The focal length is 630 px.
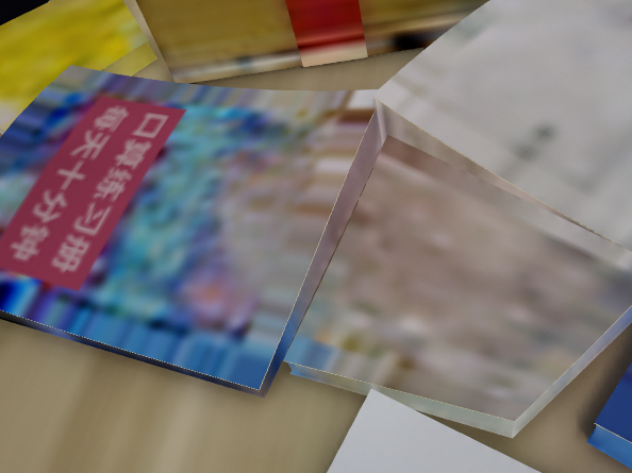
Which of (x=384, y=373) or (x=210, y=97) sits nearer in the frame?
(x=384, y=373)

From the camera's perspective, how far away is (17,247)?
307 millimetres

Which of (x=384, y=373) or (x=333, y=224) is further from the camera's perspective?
(x=333, y=224)

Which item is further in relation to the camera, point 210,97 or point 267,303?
point 210,97

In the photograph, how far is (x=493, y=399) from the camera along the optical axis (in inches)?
8.59

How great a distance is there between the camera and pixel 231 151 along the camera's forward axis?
31.4 cm

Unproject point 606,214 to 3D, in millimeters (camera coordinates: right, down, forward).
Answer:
(115, -9, 246)

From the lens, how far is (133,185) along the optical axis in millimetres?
315

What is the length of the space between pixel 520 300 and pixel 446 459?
6.8 cm

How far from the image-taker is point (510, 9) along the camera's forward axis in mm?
320

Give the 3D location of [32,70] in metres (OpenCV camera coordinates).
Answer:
(-0.184, -0.108, 0.408)

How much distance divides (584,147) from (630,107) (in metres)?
0.031

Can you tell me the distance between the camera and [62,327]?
282 millimetres

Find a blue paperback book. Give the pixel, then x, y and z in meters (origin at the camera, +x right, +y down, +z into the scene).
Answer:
(123, 219), at (-0.093, -0.008, 0.305)

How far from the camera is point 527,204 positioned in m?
0.255

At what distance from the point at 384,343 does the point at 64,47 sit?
0.311 metres

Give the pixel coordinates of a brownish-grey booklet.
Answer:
[432, 337]

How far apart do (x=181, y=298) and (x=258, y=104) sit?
0.114m

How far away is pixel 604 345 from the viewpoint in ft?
0.778
